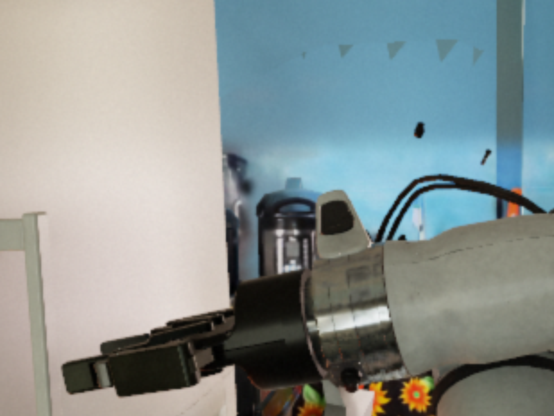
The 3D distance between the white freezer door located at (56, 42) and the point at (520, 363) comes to 0.443 m.
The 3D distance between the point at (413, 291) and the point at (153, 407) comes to 0.445 m.
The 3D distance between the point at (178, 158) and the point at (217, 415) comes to 0.321 m.
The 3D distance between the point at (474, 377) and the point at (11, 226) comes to 0.330 m.
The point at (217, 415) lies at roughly 1.222 m from the camera.
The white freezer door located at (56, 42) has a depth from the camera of 0.845 m.
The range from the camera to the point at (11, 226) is 0.724 m.
